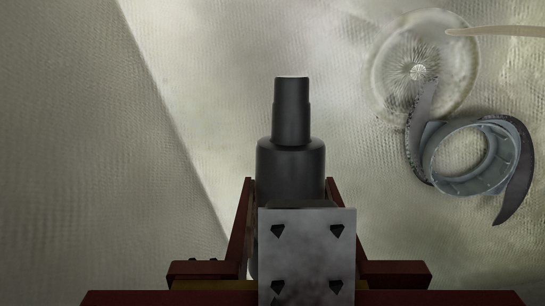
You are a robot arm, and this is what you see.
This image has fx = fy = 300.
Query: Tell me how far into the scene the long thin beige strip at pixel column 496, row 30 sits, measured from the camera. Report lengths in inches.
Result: Approximately 6.2 inches.
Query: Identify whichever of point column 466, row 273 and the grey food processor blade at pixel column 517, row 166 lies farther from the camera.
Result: Point column 466, row 273 is further.
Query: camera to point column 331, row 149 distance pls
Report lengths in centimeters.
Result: I'd estimate 26.5 centimeters.
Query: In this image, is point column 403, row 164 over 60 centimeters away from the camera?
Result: no
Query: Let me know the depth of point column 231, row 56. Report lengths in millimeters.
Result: About 241 millimeters from the camera.
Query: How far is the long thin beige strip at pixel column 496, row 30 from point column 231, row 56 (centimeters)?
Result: Around 17.4 centimeters, point to point.
